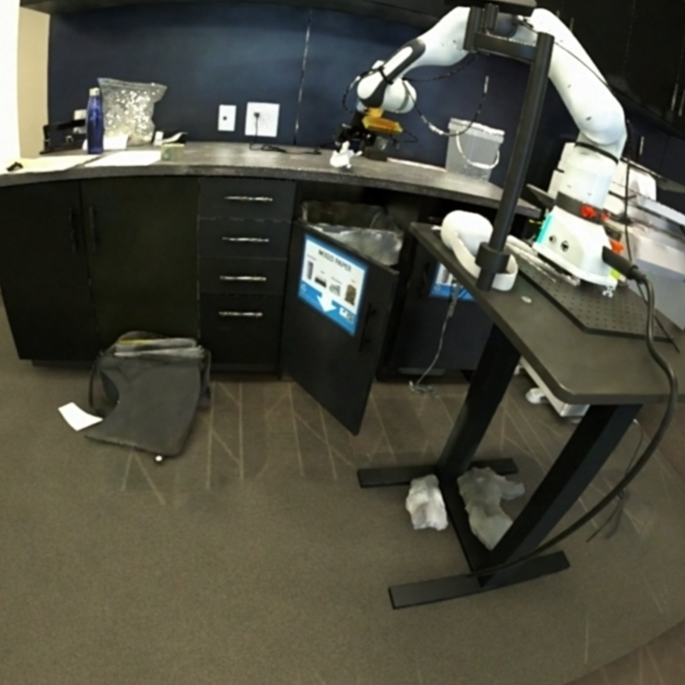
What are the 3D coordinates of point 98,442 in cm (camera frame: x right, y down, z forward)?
(-83.9, 33.6, 128.0)

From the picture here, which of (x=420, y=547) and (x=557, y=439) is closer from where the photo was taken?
(x=420, y=547)

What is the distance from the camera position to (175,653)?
0.765 metres

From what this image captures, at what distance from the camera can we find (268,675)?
0.770 meters

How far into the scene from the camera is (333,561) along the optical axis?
1.081 m

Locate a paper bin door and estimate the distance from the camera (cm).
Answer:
[360,289], 121.5 cm

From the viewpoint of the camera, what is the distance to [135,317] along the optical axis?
4.746 feet

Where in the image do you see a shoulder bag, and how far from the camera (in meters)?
(147, 396), 1.353 meters

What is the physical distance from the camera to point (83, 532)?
3.210ft

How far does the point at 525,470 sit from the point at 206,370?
1273 millimetres

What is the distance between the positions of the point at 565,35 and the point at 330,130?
1255 mm

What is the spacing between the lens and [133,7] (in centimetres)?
127.8

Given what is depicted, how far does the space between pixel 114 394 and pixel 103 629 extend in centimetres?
87.7

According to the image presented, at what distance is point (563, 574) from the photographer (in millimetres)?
1112

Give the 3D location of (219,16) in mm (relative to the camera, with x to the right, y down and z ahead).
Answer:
(-476, -1391, 1396)

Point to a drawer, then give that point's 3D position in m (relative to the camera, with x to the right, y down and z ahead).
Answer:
(209,276), at (-0.456, -0.234, 1.426)

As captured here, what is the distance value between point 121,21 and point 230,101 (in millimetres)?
638

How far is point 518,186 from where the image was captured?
607 millimetres

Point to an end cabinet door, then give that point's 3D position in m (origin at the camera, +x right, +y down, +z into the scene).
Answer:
(44, 295), at (-1.088, -0.193, 1.307)

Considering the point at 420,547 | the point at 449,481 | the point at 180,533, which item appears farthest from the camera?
the point at 449,481

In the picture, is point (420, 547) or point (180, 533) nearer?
point (180, 533)
